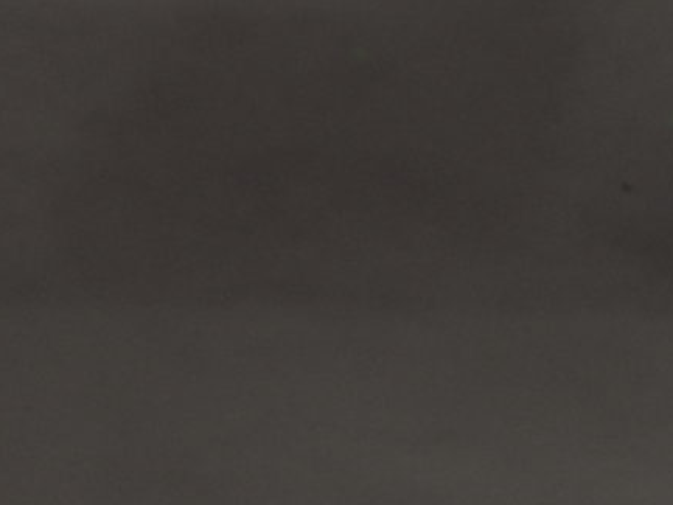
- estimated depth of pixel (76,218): 29.9cm.
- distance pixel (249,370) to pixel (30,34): 13.3cm.
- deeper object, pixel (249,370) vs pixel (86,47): Pixel (86,47).
